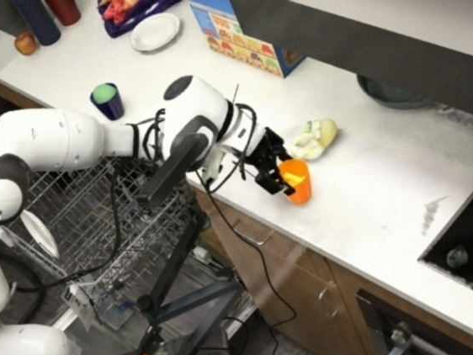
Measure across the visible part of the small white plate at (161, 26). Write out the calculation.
True span ~ 15.5 cm
Edges: (130, 43), (179, 19)
Apparent span = sqrt((179 - 130)**2 + (43 - 19)**2) = 55 px
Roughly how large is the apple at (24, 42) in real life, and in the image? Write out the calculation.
True span ~ 6.6 cm
Edges: (18, 36), (33, 52)
Apparent span = sqrt((33 - 18)**2 + (52 - 36)**2) = 22 px
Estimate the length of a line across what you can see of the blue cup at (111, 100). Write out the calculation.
True span ~ 6.7 cm
Edges: (98, 109), (120, 95)
Apparent span = sqrt((120 - 98)**2 + (109 - 95)**2) = 26 px
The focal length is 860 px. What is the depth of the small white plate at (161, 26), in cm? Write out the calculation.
Depth = focal length * true span / apparent span = 860 * 15.5 / 55 = 242.4 cm
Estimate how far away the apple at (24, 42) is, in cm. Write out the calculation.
Depth = focal length * true span / apparent span = 860 * 6.6 / 22 = 258.0 cm
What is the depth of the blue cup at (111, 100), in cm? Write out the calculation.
Depth = focal length * true span / apparent span = 860 * 6.7 / 26 = 221.6 cm
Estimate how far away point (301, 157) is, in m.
1.937
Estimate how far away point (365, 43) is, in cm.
119.2
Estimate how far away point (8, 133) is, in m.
1.434
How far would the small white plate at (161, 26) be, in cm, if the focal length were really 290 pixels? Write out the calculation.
Depth = focal length * true span / apparent span = 290 * 15.5 / 55 = 81.7 cm
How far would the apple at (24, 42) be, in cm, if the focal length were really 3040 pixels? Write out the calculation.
Depth = focal length * true span / apparent span = 3040 * 6.6 / 22 = 912.0 cm
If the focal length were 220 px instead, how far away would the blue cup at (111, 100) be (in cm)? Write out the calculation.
Depth = focal length * true span / apparent span = 220 * 6.7 / 26 = 56.7 cm
